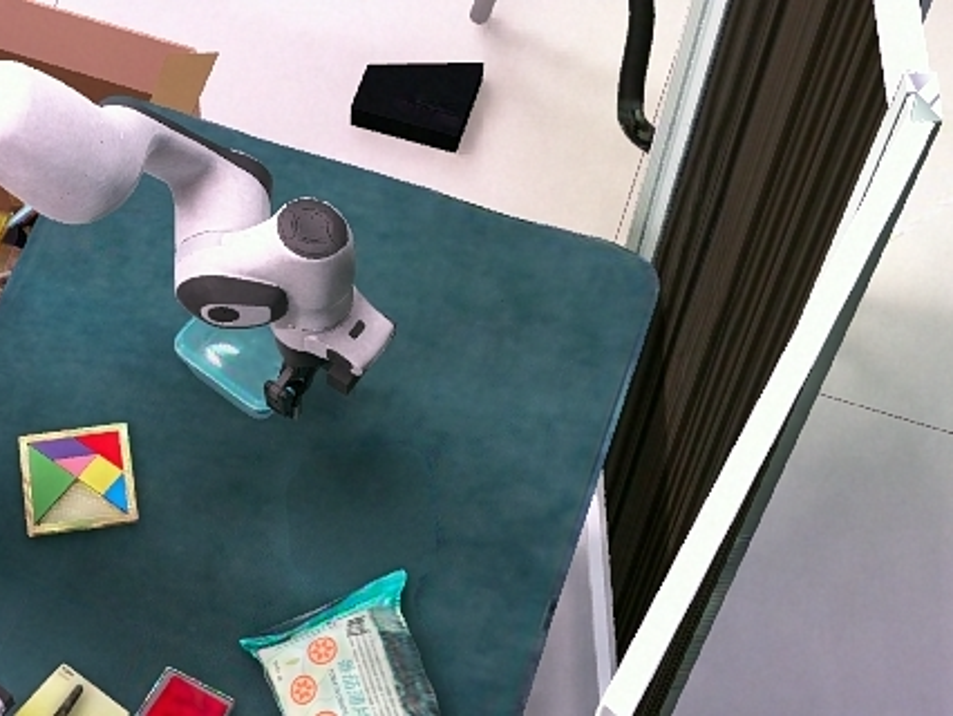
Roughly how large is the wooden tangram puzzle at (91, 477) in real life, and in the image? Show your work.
Actual size: about 11.9 cm
Endpoints: (22, 486), (131, 472)
Size in pixels = sqrt((131 - 22)^2 + (486 - 472)^2) = 110 px
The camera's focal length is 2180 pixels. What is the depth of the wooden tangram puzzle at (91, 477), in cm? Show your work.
Distance = focal length * actual size / size in pixels = 2180 * 11.9 / 110 = 235.8 cm
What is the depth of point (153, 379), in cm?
244.6
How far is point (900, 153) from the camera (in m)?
1.44
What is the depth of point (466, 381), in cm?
245.6
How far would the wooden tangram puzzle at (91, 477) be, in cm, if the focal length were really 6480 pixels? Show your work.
Distance = focal length * actual size / size in pixels = 6480 * 11.9 / 110 = 701.0 cm
